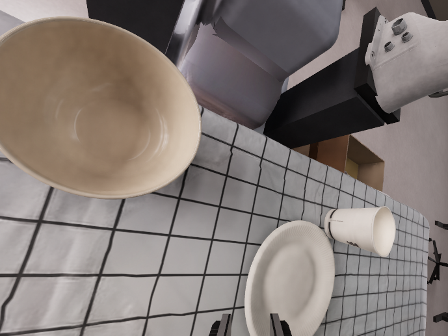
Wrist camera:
To bring the tool in line with the white plate seen at (286, 266), nudge it right.
The white plate seen at (286, 266) lies ahead of the gripper tips, along the gripper axis, by 11.8 centimetres.
Along the gripper's pointing direction, the white paper cup seen at (345, 228) lies ahead of the fingertips by 13.9 centimetres.
The Euclidean distance from the gripper fingertips to the point at (155, 135) is 18.9 centimetres.
Measured along the approach axis, the fingertips are short of the point at (361, 288) by 24.6 centimetres.
The axial distance from the jaws to the point at (241, 312) is 8.2 centimetres.
From the wrist cam's viewpoint, getting the tool on the white paper cup seen at (345, 228) means going up.
